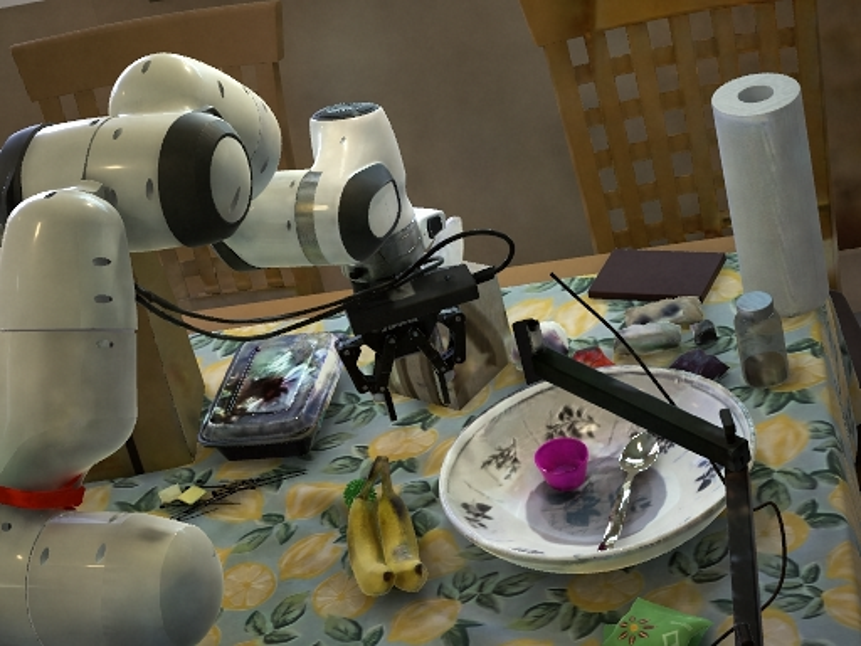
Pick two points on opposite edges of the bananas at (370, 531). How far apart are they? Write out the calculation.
Physical size ≈ 7.2 cm
Edges: (346, 539), (410, 519)
Size in pixels = √((410 - 346)² + (539 - 519)²) = 67 px
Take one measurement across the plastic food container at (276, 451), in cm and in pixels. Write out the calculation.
Physical size ≈ 10.9 cm
Edges: (223, 456), (312, 444)
Size in pixels = √((312 - 223)² + (456 - 444)²) = 90 px
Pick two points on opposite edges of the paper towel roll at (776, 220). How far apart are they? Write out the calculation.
Physical size ≈ 29.3 cm
Edges: (752, 74), (793, 317)
Size in pixels = √((793 - 752)² + (317 - 74)²) = 246 px
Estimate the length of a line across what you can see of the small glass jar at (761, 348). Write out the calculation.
Physical size ≈ 5.2 cm
Edges: (738, 353), (784, 345)
Size in pixels = √((784 - 738)² + (353 - 345)²) = 47 px
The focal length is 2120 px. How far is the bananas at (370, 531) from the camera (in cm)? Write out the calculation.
Depth = focal length × physical size / size in pixels = 2120 × 7.2 / 67 = 227.8 cm
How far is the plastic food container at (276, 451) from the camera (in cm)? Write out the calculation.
Depth = focal length × physical size / size in pixels = 2120 × 10.9 / 90 = 256.8 cm
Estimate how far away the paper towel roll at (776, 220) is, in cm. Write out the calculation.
Depth = focal length × physical size / size in pixels = 2120 × 29.3 / 246 = 252.5 cm
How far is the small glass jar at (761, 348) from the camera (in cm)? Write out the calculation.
Depth = focal length × physical size / size in pixels = 2120 × 5.2 / 47 = 234.6 cm
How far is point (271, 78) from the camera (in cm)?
316.9
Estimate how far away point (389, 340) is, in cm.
221.9
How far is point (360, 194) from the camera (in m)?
2.042
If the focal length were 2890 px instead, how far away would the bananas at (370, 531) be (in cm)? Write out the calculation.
Depth = focal length × physical size / size in pixels = 2890 × 7.2 / 67 = 310.6 cm
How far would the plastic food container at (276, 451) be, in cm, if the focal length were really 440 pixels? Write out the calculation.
Depth = focal length × physical size / size in pixels = 440 × 10.9 / 90 = 53.3 cm
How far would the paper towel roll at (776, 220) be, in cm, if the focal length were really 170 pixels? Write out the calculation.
Depth = focal length × physical size / size in pixels = 170 × 29.3 / 246 = 20.2 cm
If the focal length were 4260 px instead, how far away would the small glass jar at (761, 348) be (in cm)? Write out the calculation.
Depth = focal length × physical size / size in pixels = 4260 × 5.2 / 47 = 471.3 cm
